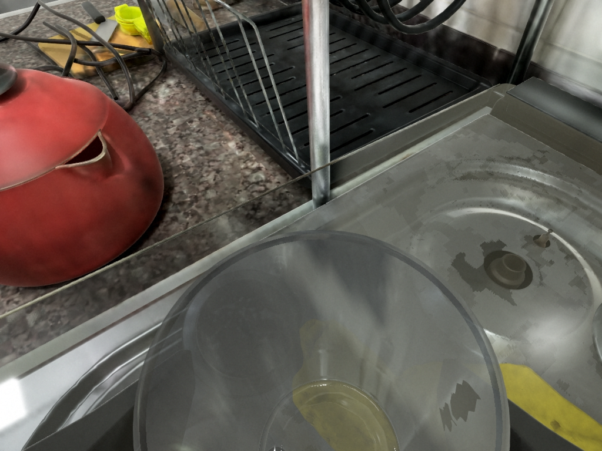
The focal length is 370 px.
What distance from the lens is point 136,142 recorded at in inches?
12.40

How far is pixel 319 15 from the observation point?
8.16 inches

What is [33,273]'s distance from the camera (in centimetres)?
28.2

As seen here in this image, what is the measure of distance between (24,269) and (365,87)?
1.280 ft

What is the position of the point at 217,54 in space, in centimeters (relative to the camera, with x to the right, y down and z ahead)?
(-12.0, -24.6, 52.6)

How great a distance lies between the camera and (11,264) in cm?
27.1

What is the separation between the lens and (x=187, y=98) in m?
0.492

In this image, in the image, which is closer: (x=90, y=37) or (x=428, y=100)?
(x=428, y=100)

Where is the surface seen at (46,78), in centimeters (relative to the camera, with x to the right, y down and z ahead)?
(-19.6, -11.4, 28.2)

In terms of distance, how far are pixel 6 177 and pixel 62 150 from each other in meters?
0.038

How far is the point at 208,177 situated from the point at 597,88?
403 mm

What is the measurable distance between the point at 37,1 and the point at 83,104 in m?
0.493

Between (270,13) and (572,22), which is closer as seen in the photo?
(572,22)

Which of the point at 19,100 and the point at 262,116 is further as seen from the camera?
the point at 262,116

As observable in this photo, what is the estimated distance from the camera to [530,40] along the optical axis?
0.362m

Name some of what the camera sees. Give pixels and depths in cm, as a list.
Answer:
- black dish rack (238, 38): 55.9 cm
- red rounded container (87, 216): 27.6 cm
- chopping knife (106, 30): 59.2 cm
- stove grate (97, 65): 47.7 cm

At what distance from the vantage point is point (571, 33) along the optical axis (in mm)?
358

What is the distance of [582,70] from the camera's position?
36.5 centimetres
